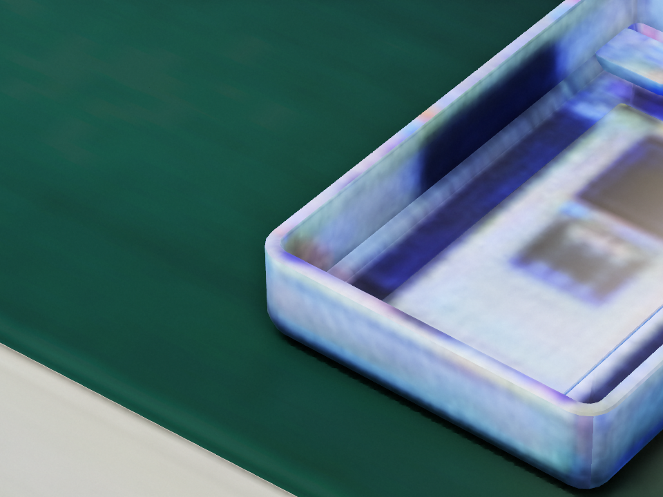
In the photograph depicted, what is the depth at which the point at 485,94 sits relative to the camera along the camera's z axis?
0.614 meters

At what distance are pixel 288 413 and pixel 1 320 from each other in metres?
0.056

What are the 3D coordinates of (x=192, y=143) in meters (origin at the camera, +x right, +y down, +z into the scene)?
(-0.026, -0.020, 0.630)

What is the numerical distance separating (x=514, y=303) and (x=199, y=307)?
55mm

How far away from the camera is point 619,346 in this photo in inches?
22.85

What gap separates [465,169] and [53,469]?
0.108m

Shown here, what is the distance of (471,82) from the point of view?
2.003ft

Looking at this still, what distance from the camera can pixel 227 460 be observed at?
1.852ft

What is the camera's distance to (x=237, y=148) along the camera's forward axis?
62.8 centimetres

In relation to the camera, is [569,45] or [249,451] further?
[569,45]

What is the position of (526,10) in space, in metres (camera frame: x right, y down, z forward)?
(0.038, -0.046, 0.660)

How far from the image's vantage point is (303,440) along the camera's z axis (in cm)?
56.8

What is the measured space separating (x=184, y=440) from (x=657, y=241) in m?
0.099

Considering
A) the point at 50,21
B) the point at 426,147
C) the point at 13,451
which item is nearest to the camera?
the point at 13,451

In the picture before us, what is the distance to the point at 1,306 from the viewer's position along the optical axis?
1.953 ft

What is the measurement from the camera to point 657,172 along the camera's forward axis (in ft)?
2.019

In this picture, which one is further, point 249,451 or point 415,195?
point 415,195

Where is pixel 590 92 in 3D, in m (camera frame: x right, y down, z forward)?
(0.048, -0.029, 0.635)

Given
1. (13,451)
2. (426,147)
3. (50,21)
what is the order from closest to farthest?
(13,451) < (426,147) < (50,21)

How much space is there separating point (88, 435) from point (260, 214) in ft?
0.242

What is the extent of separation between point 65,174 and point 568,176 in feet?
0.301

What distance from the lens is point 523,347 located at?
58.0 cm

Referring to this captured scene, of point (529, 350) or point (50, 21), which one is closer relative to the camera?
point (529, 350)
